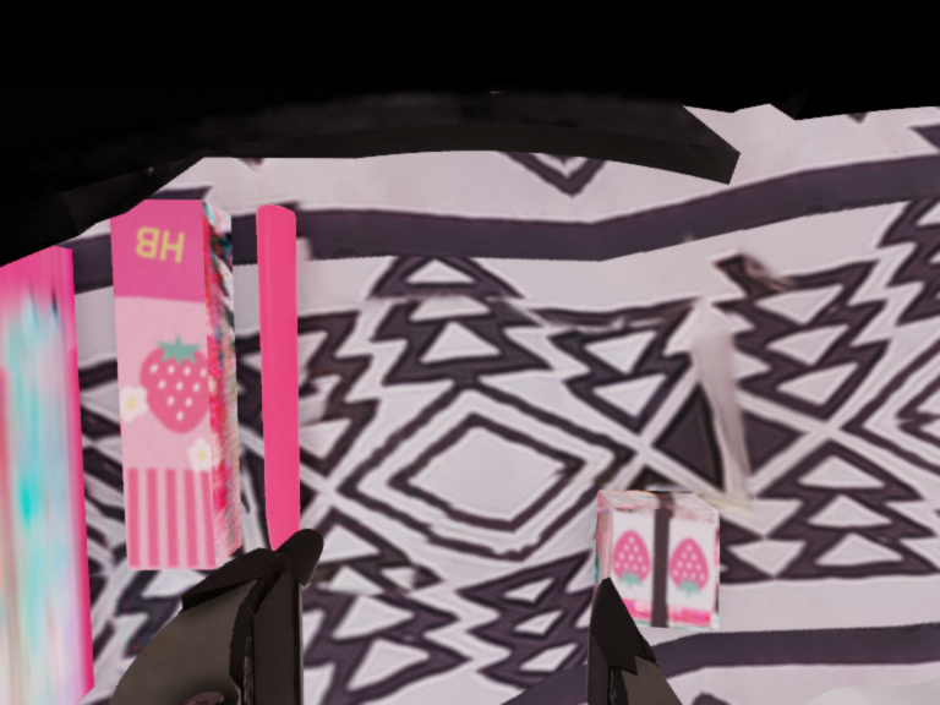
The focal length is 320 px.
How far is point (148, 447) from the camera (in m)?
0.15
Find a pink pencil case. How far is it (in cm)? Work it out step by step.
Position in the image: (182, 388)
Endpoints: (169, 199), (183, 568)
Size in the image = √((183 - 169)² + (568 - 199)²) = 369 px
True size ≈ 17.0 cm
Depth = focal length × true size / size in the image = 320 × 17.0 / 369 = 14.7 cm
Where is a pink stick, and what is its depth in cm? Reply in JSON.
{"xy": [288, 509], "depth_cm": 15.6}
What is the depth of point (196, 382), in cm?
14.8
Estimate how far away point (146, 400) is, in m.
0.15
